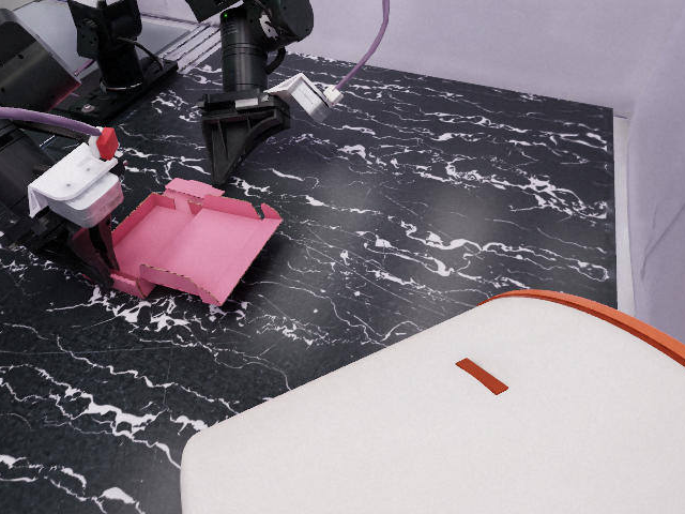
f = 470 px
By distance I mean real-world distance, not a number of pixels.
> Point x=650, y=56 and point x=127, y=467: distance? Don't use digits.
Eight hundred seventy-four millimetres.
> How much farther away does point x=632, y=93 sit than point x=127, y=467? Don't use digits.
Three hundred ninety-two millimetres.
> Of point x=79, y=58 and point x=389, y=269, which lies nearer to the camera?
Point x=389, y=269.
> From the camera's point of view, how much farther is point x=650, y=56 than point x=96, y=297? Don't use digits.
Two hundred thirty-three millimetres.
